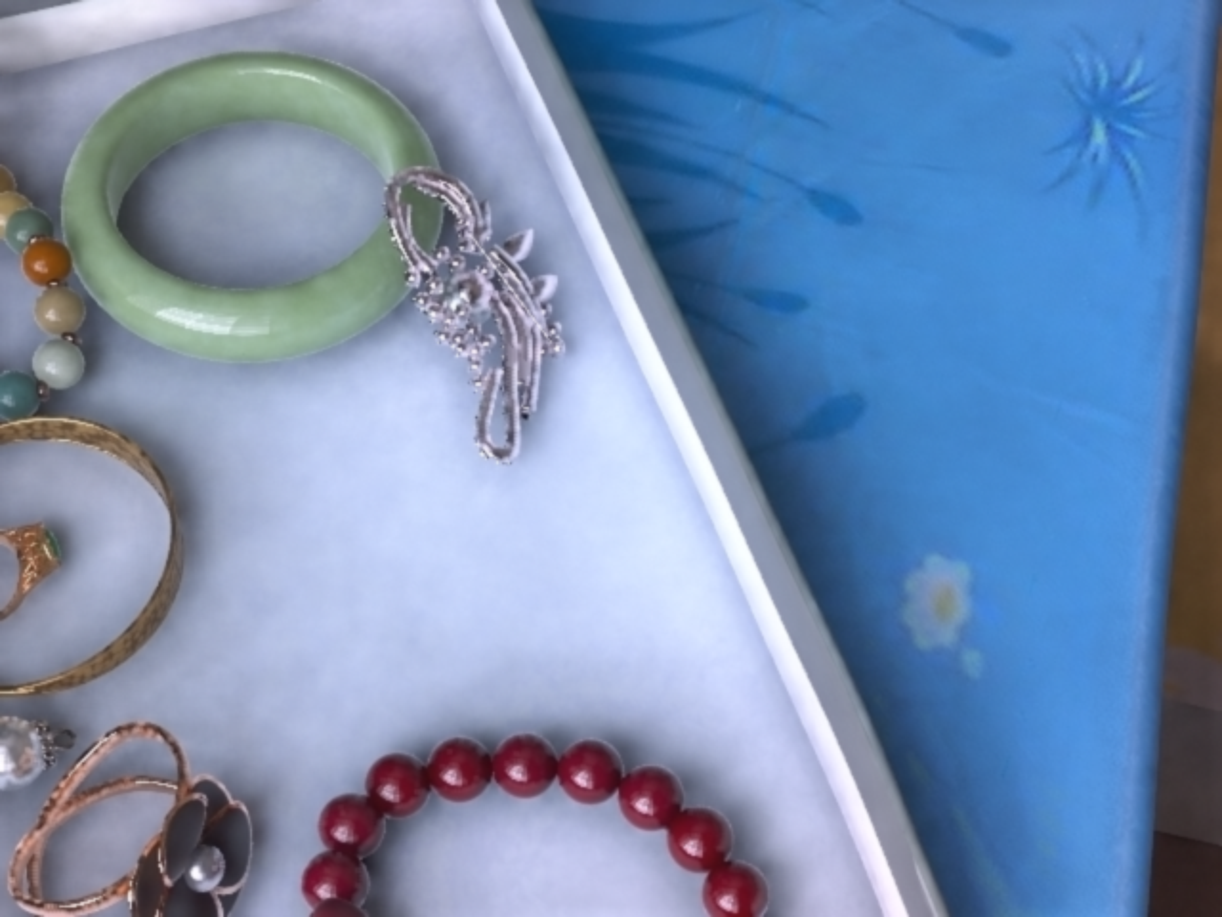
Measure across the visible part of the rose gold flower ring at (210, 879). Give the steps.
Actual size ~ 4.0 cm
Edge pixels: (38, 819), (250, 819)
Size in pixels = 250 - 38 = 212 px
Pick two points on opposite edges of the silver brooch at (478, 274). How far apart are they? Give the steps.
Actual size ~ 5.6 cm
Edge pixels: (432, 168), (536, 408)
Size in pixels = sqrt((536 - 432)**2 + (408 - 168)**2) = 262 px
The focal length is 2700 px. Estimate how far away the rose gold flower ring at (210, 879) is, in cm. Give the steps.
Distance from the camera = focal length * actual size / size in pixels = 2700 * 4.0 / 212 = 50.9 cm
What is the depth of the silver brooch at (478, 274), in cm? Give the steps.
Distance from the camera = focal length * actual size / size in pixels = 2700 * 5.6 / 262 = 57.7 cm
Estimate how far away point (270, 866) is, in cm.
50.0
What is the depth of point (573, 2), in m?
0.632
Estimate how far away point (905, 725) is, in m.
0.523
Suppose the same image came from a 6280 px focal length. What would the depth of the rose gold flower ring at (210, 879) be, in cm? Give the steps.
Distance from the camera = focal length * actual size / size in pixels = 6280 * 4.0 / 212 = 118.5 cm
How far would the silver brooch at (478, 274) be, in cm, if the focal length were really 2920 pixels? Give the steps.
Distance from the camera = focal length * actual size / size in pixels = 2920 * 5.6 / 262 = 62.4 cm
